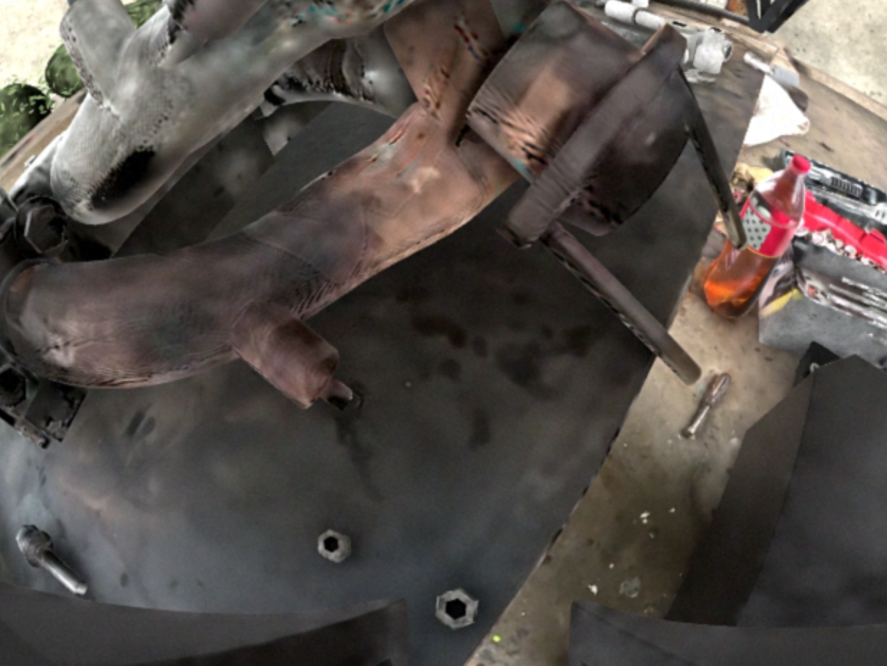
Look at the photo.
**From the camera's perspective on the wrist, up or down to point at the bolt at (79,584)?**
down

**camera to the surface at (672,104) distance pls**
approx. 106 mm

**In your own frame, how far and which ways do you need to move to touch the surface at (98,435)?**
left 176 mm, up 19 mm, forward 55 mm

**which way to nudge the arm for the metal nut at (443,617), left or right**
left

**Which side would I find the bolt at (79,584) on relative to my fingers, left or right?**
left

